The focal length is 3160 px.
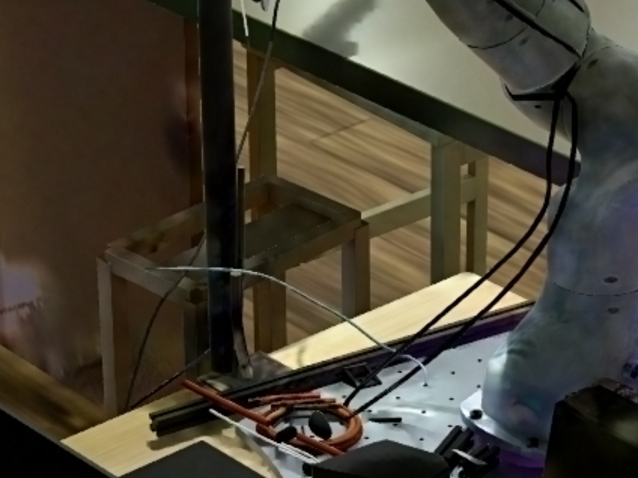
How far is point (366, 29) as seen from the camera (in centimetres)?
375.8

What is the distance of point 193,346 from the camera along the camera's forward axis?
4204mm

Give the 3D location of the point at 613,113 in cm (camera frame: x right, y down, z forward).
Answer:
(28.4, -12.1, 304.6)

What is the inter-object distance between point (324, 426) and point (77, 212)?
4.989 feet

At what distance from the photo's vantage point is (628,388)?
123.40 inches

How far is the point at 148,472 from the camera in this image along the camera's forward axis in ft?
9.987

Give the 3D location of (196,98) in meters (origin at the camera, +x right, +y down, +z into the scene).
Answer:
(-0.170, -0.195, 4.369)

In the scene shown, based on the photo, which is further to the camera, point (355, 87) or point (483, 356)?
point (355, 87)

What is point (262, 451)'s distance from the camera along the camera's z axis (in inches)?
127.13

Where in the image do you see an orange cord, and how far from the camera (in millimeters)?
[301, 402], 3279 millimeters

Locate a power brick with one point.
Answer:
[364, 471]

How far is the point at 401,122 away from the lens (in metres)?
4.240

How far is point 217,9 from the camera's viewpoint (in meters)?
3.198

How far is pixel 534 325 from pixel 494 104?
0.431 m

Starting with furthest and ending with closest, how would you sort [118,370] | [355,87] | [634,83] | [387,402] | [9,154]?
1. [9,154]
2. [118,370]
3. [355,87]
4. [387,402]
5. [634,83]

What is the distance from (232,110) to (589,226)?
1.302 ft

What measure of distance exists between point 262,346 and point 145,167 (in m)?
0.324

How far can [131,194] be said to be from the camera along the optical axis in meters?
4.540

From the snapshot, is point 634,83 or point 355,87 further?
point 355,87
